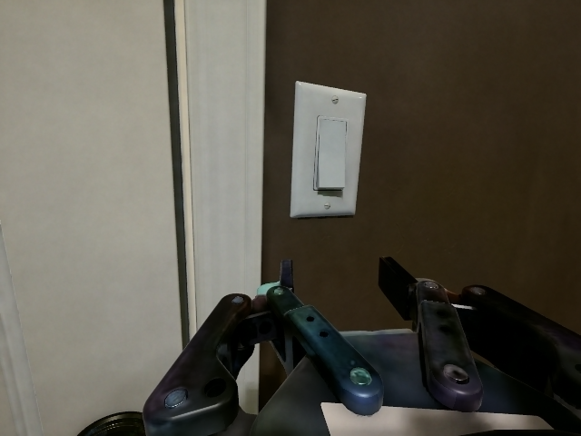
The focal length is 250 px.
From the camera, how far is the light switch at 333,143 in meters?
~0.232 metres.
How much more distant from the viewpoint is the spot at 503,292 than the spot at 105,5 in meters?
~0.266 metres.
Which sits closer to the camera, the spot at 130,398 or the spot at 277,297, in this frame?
The spot at 277,297.
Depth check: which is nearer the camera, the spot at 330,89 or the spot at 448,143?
The spot at 330,89.
